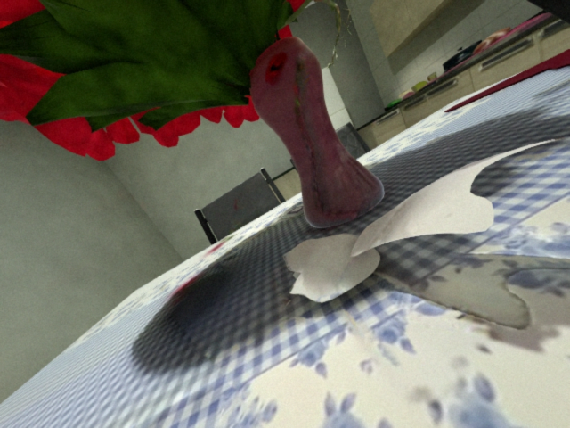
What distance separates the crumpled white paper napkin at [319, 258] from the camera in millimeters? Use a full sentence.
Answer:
Relative to the camera, the crumpled white paper napkin at [319, 258] sits at a depth of 147 mm.
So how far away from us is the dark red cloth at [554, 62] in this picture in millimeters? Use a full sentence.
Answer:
The range from the camera to the dark red cloth at [554, 62] is 366 mm.
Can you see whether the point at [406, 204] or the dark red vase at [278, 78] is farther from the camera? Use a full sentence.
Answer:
In this photo, of the point at [406, 204] and the dark red vase at [278, 78], the more distant one is the dark red vase at [278, 78].
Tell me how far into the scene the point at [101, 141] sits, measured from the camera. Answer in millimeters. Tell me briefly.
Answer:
The depth of the point at [101, 141] is 271 mm.
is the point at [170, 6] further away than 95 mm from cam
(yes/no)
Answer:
Yes
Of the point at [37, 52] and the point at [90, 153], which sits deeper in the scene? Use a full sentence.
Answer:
Between the point at [37, 52] and the point at [90, 153], the more distant from the lens is the point at [90, 153].
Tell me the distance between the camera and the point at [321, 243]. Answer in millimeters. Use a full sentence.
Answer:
The camera's distance to the point at [321, 243] comes out to 158 mm.
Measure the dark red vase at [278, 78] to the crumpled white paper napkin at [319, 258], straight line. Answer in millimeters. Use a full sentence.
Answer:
A string stretched from the dark red vase at [278, 78] to the crumpled white paper napkin at [319, 258] would measure 213 mm.
